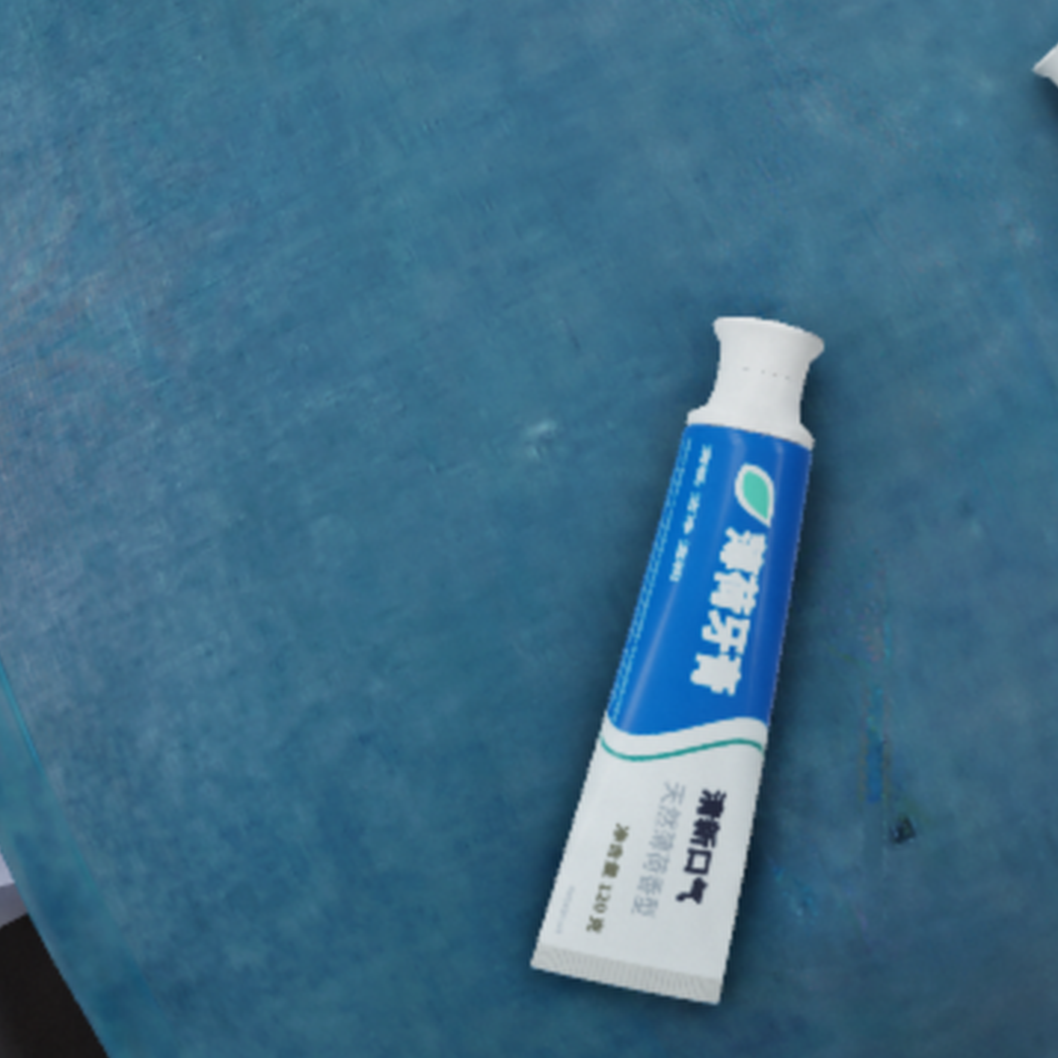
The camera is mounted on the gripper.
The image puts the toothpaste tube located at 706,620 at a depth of 28.8 cm.
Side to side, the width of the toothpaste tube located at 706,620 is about 4.4 cm.
